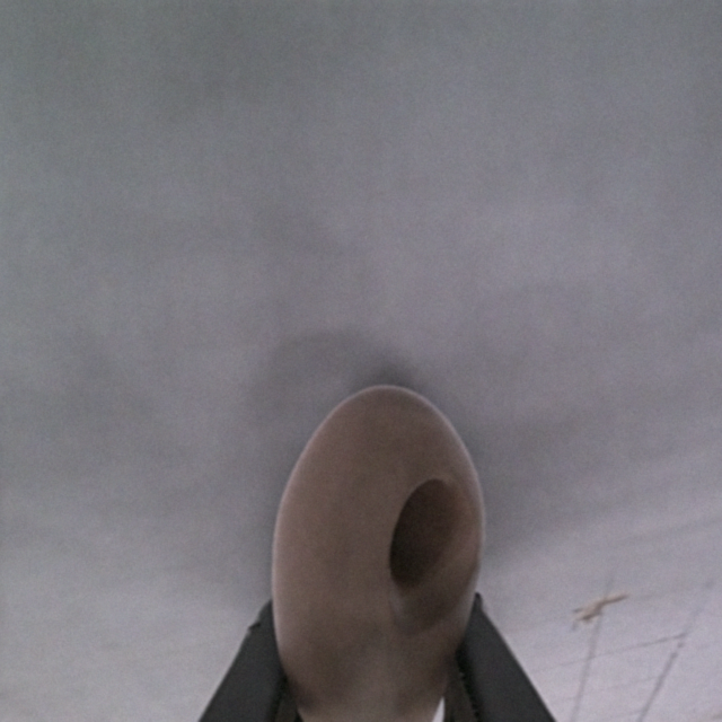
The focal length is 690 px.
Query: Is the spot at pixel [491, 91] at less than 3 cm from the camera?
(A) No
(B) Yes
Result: A
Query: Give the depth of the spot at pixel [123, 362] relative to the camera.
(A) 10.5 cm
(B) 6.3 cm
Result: B
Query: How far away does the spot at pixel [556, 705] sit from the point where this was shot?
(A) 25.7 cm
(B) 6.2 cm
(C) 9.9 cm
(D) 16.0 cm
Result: D
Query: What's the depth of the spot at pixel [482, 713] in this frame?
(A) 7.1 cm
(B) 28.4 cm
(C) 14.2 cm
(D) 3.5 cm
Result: A
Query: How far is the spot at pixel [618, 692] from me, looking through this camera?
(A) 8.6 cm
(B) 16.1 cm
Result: B
